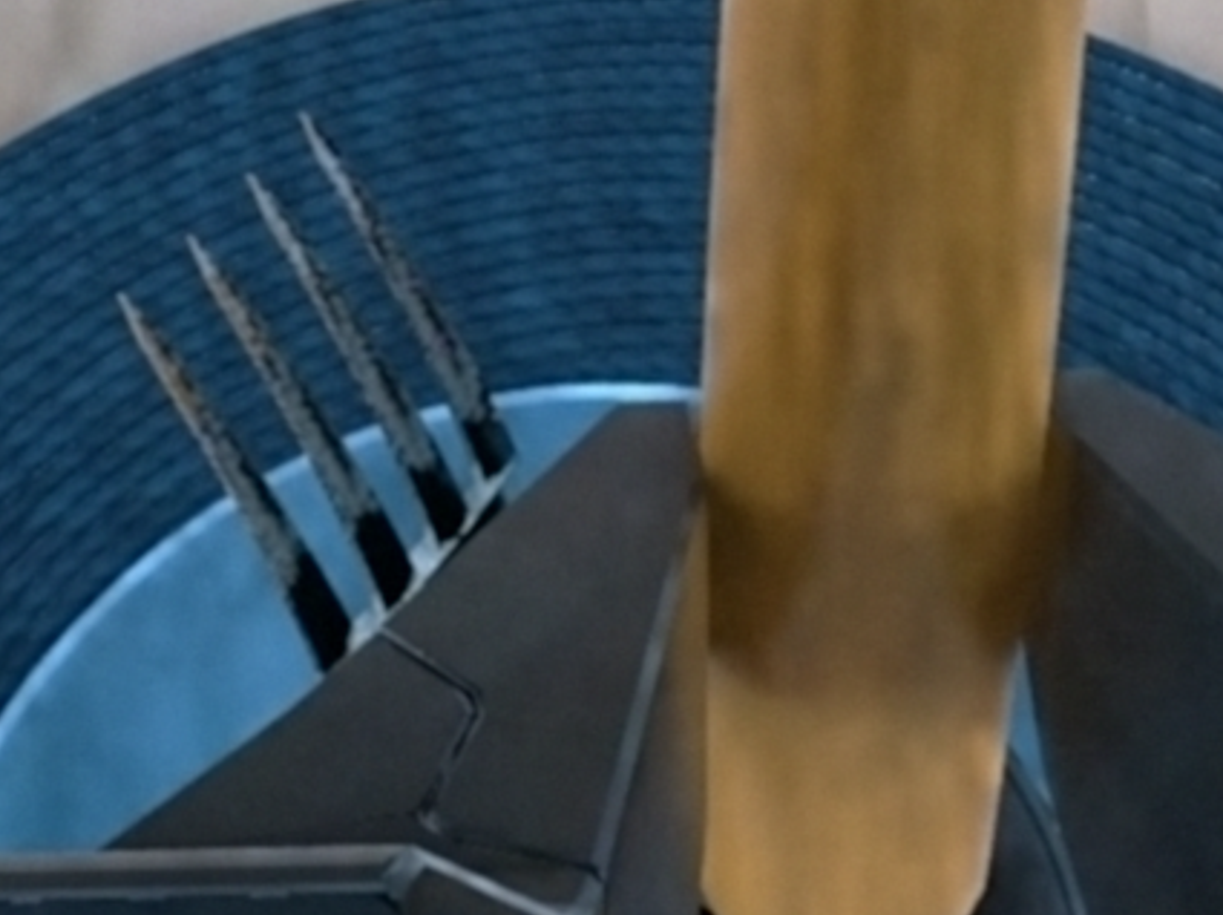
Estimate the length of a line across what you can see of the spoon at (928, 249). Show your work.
Actual span ≈ 1.4 cm
Endpoints: (711, 234), (1064, 259)
Span in the image = √((1064 - 711)² + (259 - 234)²) = 354 px
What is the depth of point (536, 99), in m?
0.366
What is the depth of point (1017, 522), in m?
0.098
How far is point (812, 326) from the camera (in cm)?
8.5
